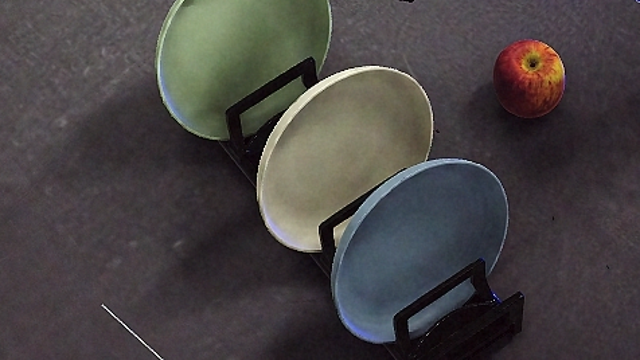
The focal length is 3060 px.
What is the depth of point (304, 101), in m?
2.81
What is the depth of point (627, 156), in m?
2.98
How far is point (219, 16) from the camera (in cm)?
294.5
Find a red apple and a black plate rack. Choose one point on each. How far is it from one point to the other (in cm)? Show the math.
Red apple: at (534, 66), depth: about 297.2 cm
Black plate rack: at (441, 339), depth: about 287.0 cm
Offset across the image: about 27.3 cm
Depth offset = 297.2 - 287.0 = 10.2 cm
Distance = sqrt(offset across the image^2 + depth offset^2) = sqrt(27.3^2 + 10.2^2) = 29.1 cm
